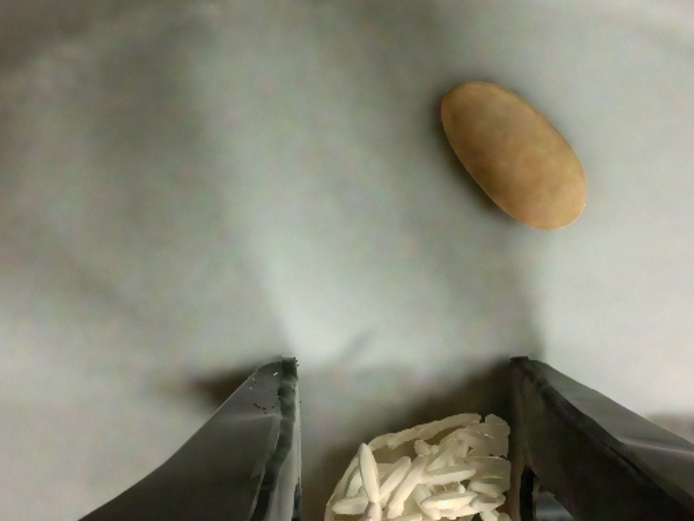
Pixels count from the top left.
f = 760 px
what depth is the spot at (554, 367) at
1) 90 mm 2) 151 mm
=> 1
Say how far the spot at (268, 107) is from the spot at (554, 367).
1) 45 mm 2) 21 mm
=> 1
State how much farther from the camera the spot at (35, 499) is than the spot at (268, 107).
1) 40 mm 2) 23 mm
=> 2
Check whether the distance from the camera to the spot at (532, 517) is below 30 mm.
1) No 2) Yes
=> 1
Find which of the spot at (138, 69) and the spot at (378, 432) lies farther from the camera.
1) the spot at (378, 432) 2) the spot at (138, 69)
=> 1
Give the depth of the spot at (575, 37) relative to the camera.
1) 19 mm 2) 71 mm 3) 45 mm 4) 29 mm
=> 2
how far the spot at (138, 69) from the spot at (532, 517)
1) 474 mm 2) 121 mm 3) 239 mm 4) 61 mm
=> 4
